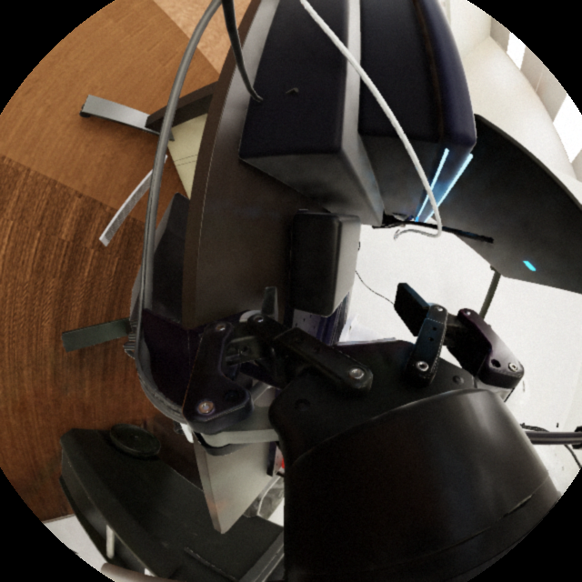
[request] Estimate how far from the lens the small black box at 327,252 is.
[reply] 20.7 centimetres.
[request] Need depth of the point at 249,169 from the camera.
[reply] 16.7 centimetres.
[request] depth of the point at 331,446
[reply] 4.1 centimetres.
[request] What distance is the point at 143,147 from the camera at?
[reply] 66.8 centimetres.
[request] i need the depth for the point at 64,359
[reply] 53.3 centimetres.
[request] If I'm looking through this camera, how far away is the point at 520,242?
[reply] 18.8 centimetres.
